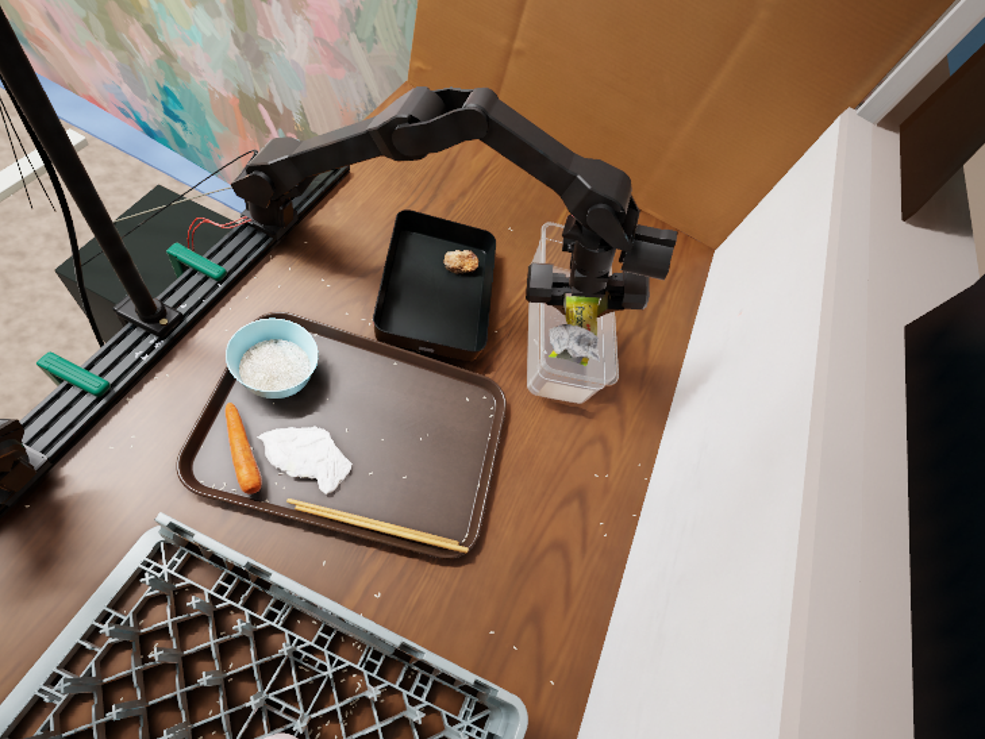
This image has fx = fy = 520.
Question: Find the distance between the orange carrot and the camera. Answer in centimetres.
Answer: 65.8

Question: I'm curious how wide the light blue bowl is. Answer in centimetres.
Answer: 12.4

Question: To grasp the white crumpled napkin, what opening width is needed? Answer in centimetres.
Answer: 7.7

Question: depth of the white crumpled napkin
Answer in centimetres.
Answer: 71.5

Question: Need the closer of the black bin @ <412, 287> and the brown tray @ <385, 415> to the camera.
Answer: brown tray

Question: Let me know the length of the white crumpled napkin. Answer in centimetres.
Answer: 12.6

